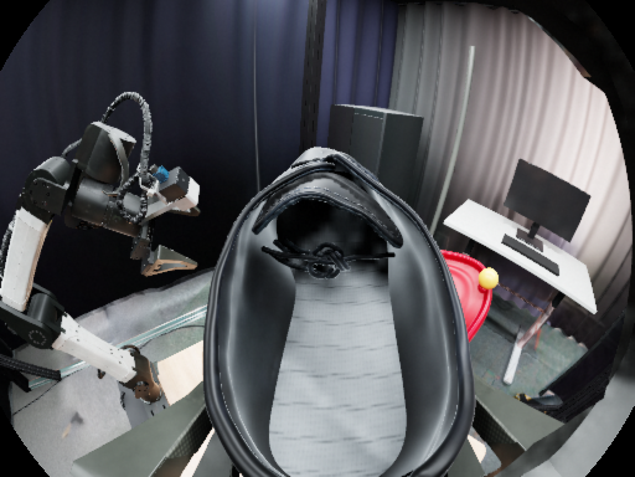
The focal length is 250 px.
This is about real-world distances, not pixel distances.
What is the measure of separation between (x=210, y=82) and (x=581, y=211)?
2319mm

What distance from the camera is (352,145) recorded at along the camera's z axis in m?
1.55

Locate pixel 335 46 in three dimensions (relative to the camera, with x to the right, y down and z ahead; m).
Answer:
(0.125, -1.333, 1.356)

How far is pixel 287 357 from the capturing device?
0.350 ft

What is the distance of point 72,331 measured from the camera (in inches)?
10.38

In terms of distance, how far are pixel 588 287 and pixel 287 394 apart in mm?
1786

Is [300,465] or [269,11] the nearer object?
[300,465]

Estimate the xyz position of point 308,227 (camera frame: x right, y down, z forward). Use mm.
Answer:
(-7, -8, 198)

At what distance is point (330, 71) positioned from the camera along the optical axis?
1447mm

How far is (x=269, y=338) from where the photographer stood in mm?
103

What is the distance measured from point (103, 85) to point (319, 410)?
5.334 ft

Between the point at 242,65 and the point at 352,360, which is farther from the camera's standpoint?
the point at 242,65

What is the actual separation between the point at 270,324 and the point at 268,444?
2.14 inches

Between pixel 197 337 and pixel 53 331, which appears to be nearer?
pixel 53 331

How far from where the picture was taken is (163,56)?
917 millimetres

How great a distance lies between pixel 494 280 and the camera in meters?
0.27

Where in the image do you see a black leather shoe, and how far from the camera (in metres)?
(318,306), 0.136 metres

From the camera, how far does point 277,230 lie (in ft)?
0.64
